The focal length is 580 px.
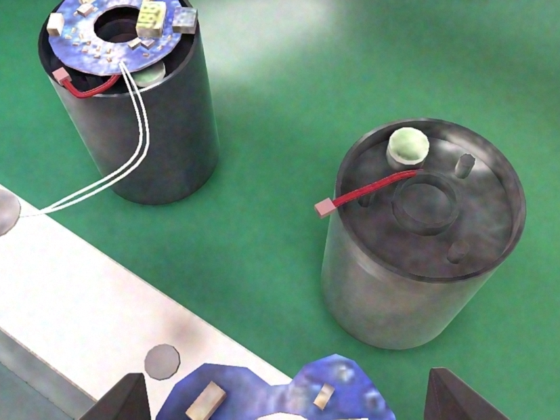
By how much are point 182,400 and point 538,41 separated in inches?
11.37

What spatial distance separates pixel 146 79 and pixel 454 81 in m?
0.172

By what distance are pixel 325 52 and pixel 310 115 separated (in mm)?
43

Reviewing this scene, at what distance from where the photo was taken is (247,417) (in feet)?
0.367

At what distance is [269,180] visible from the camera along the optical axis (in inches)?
10.95

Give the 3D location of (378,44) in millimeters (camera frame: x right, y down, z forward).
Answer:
(53, -90, 317)

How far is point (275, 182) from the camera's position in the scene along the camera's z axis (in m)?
0.277

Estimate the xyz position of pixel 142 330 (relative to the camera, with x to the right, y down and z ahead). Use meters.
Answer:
(-0.057, 0.050, 0.242)

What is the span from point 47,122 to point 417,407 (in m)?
0.220

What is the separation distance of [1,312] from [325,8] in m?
0.228

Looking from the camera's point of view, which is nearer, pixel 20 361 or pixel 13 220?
pixel 13 220

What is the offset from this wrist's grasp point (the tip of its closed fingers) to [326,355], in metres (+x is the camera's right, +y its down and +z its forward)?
(0.018, 0.025, 0.130)

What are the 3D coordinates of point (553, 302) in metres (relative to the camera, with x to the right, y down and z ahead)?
(0.117, 0.039, 0.250)

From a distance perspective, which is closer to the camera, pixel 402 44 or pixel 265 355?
pixel 265 355

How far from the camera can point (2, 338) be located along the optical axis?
0.787ft

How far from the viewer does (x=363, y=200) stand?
187 millimetres

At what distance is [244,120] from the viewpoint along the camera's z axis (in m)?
0.294

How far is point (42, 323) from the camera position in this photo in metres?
0.243

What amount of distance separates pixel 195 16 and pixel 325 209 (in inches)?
3.55

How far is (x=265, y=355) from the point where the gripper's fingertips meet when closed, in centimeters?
13.3

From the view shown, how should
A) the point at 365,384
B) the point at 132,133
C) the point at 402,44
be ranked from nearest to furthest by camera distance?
the point at 365,384
the point at 132,133
the point at 402,44

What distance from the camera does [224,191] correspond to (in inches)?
10.84

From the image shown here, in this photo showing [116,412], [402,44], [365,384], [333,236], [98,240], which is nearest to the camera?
[116,412]

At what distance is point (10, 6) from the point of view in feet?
1.087

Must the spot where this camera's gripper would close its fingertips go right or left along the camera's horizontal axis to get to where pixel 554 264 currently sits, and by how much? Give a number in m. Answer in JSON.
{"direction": "right", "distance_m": 0.119}

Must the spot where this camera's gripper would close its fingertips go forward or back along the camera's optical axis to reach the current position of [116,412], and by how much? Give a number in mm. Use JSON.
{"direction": "back", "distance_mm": 20}

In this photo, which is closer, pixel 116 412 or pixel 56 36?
pixel 116 412
